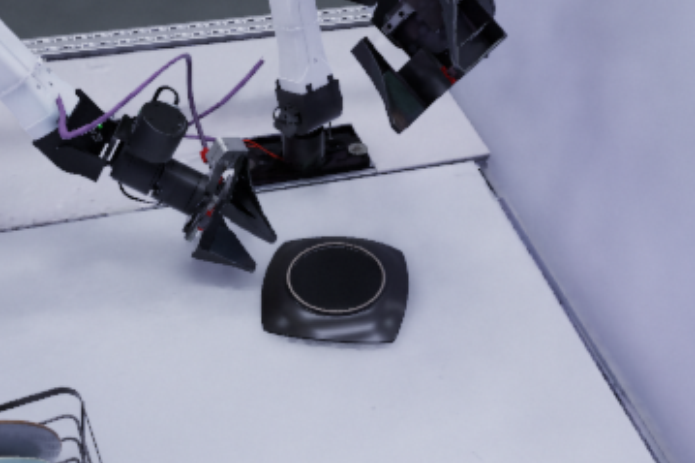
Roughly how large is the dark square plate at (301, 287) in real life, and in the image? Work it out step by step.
Real size ≈ 18.9 cm
Opposite edges: (263, 284), (408, 293)
Size in the image = √((408 − 263)² + (293 − 284)²) = 145 px
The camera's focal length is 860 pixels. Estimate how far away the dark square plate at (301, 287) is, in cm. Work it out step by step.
Depth = focal length × real size / size in the image = 860 × 18.9 / 145 = 112.1 cm
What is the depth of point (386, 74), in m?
0.883
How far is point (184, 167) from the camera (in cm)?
105.8
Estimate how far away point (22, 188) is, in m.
1.231
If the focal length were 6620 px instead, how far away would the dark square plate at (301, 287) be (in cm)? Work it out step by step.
Depth = focal length × real size / size in the image = 6620 × 18.9 / 145 = 862.9 cm
